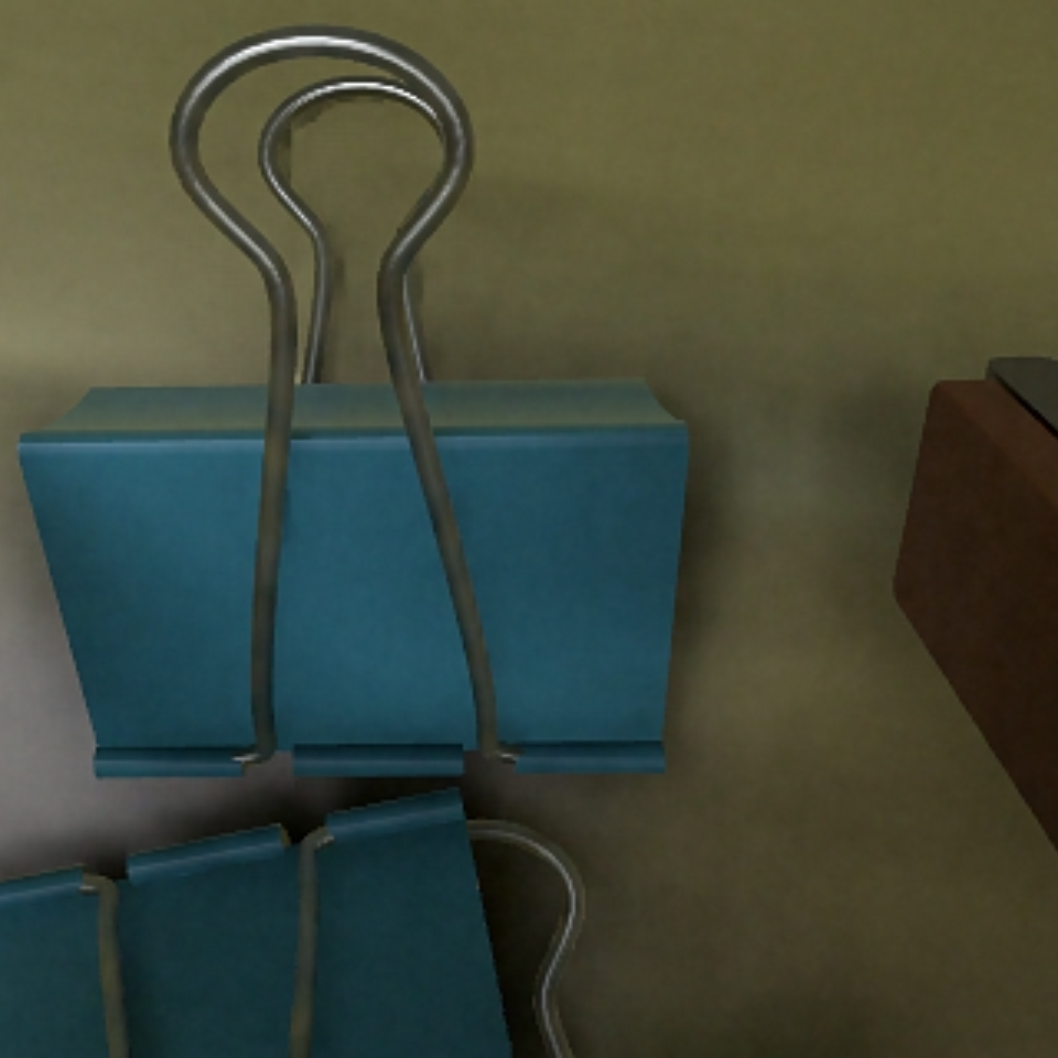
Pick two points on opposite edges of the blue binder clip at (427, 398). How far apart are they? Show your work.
True size ≈ 4.3 cm
Opposite edges: (79, 403), (654, 396)
Size in pixels = sqrt((654 - 79)^2 + (403 - 396)^2) = 575 px
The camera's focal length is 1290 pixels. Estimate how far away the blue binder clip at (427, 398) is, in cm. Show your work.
Depth = focal length * true size / size in pixels = 1290 * 4.3 / 575 = 9.6 cm
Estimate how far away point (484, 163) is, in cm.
10.7
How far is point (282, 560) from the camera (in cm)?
8.8
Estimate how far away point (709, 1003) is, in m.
0.100
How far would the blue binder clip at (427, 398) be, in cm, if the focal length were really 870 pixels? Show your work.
Depth = focal length * true size / size in pixels = 870 * 4.3 / 575 = 6.5 cm
